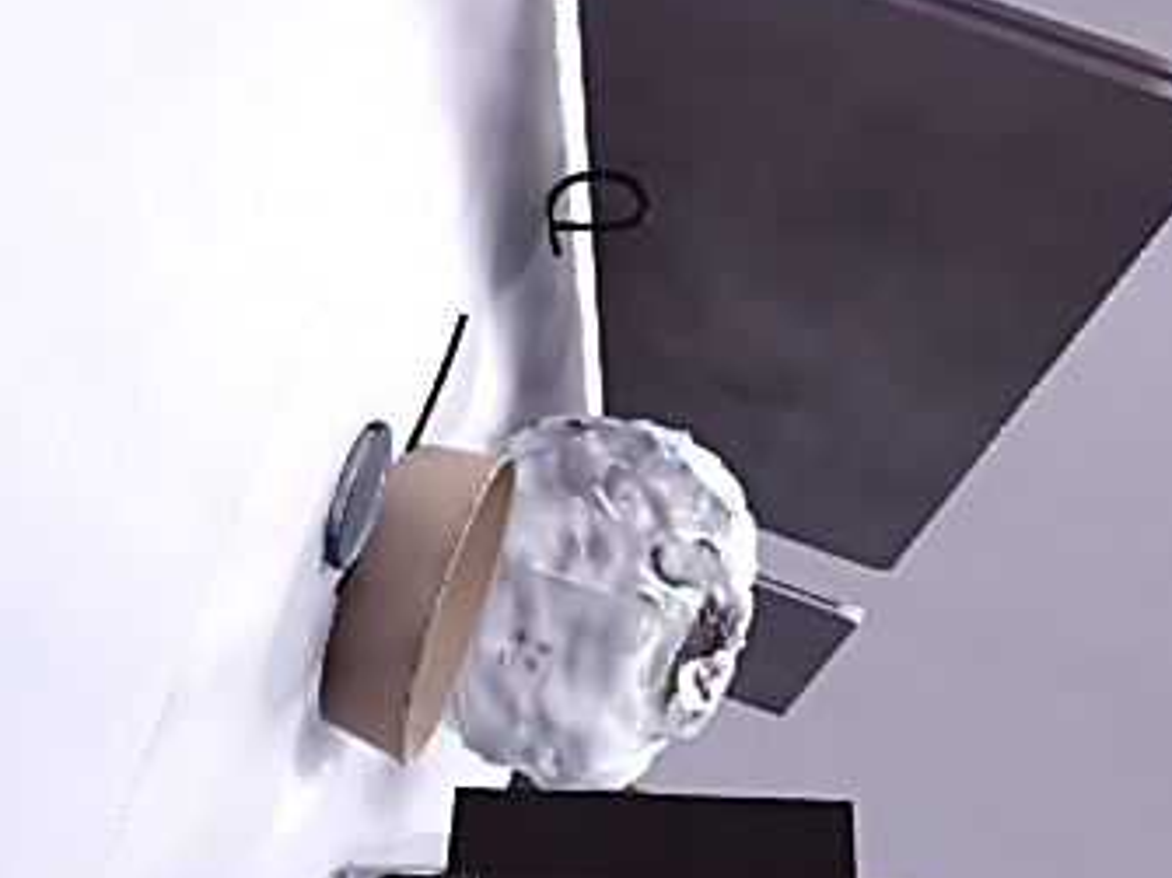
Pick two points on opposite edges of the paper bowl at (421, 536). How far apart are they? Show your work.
True span: about 16.9 cm
Edge pixels: (363, 744), (462, 447)
Apparent span = sqrt((462 - 363)^2 + (744 - 447)^2) = 313 px
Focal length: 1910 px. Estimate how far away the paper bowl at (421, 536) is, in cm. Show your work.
Depth = focal length * true span / apparent span = 1910 * 16.9 / 313 = 103.1 cm
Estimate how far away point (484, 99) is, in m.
0.933
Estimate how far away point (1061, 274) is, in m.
1.088
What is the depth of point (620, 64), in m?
1.031
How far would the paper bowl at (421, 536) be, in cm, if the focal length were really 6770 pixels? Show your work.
Depth = focal length * true span / apparent span = 6770 * 16.9 / 313 = 365.5 cm
